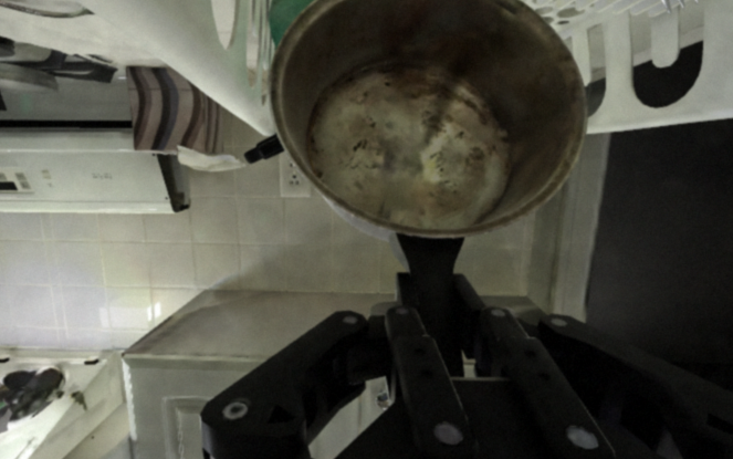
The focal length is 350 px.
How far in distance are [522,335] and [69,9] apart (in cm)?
48.8

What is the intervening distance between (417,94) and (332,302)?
60.4 centimetres

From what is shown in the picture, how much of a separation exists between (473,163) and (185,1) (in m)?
0.181

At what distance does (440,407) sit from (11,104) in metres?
0.990

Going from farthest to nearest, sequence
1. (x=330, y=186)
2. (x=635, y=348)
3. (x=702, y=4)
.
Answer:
1. (x=702, y=4)
2. (x=330, y=186)
3. (x=635, y=348)

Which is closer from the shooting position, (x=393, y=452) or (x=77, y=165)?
(x=393, y=452)

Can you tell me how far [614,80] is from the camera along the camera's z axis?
0.311 m

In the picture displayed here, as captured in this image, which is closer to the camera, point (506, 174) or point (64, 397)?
point (506, 174)

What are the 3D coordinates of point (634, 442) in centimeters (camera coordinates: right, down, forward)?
(5.8, 4.6, 7.7)

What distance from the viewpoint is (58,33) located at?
414 millimetres

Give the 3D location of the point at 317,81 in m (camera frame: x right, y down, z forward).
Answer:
(-0.031, -0.093, 0.223)

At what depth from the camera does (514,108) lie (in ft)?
0.761

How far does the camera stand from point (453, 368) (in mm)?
143

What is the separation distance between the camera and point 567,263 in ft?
2.645

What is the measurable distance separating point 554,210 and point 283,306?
25.23 inches

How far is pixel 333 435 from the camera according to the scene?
0.565m

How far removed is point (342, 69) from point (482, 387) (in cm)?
21.2

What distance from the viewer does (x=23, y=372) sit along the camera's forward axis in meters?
0.831

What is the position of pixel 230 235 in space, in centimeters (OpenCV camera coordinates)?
(-31.8, 1.3, 82.5)

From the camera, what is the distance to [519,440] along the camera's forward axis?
0.075 meters

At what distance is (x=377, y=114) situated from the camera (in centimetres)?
24.0

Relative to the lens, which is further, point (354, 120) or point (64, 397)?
point (64, 397)

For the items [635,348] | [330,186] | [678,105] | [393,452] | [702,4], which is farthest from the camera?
[702,4]
